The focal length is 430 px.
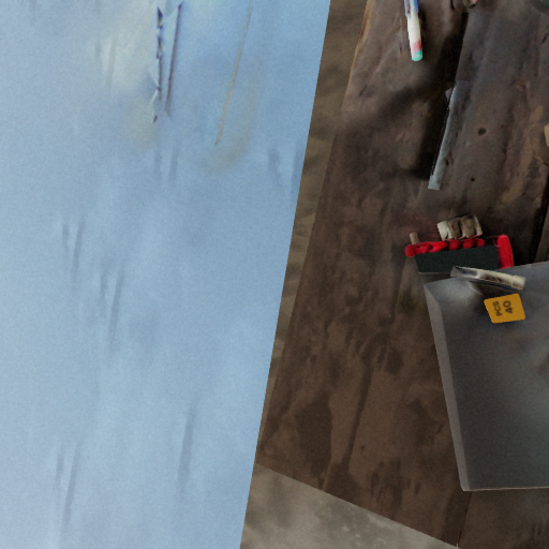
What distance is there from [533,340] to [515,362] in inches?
1.37

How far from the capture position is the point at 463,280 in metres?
0.578

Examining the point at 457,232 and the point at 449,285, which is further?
the point at 457,232

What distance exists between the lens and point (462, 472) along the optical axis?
0.550 meters

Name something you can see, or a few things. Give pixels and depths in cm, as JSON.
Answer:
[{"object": "flat steel file", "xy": [438, 169], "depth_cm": 66.5}, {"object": "white marker pen", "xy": [417, 47], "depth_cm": 67.8}]

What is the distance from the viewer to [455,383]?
0.551 meters

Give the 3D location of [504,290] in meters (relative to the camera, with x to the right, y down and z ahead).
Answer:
(0.291, 0.020, 0.542)

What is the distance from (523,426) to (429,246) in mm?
269

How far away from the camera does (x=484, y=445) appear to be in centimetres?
53.4

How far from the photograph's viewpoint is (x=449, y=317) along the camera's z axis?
0.560 metres

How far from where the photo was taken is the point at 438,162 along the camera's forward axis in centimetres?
66.6

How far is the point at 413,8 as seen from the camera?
0.683 metres

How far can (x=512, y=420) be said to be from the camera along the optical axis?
52.5 cm

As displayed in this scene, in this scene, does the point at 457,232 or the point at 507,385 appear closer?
the point at 507,385

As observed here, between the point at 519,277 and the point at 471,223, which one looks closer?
the point at 519,277

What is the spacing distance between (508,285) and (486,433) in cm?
18.7

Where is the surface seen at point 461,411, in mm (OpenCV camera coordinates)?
(238, 174, 546)

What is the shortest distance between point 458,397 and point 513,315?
4.85 inches
